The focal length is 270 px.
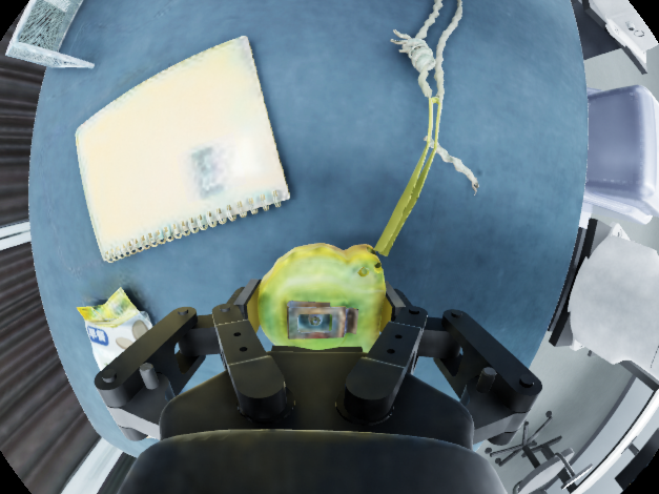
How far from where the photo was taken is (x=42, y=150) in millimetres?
176

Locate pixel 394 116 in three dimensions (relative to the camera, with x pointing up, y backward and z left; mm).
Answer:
(105, -192, -52)

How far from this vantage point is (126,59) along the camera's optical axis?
0.164m

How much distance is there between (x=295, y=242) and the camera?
0.702 feet

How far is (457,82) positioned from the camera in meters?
0.184

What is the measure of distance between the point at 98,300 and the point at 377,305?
0.308m

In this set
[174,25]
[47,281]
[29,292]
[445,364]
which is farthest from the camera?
[29,292]

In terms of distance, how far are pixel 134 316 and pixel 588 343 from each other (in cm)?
52.8

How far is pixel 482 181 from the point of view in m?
0.205

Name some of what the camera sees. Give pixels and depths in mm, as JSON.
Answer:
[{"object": "mesh container", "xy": [87, 65], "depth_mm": 150}]

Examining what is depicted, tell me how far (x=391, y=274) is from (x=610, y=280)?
26.8 centimetres

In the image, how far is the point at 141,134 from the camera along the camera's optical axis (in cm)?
17.6

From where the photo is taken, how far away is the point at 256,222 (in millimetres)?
209

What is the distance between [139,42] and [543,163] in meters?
0.427

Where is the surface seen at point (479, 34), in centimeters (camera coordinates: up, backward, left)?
(20.5, -17.0, -14.5)

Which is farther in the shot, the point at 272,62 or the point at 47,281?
the point at 47,281

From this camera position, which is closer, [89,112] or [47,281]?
[89,112]

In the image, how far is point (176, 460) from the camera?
0.069 feet
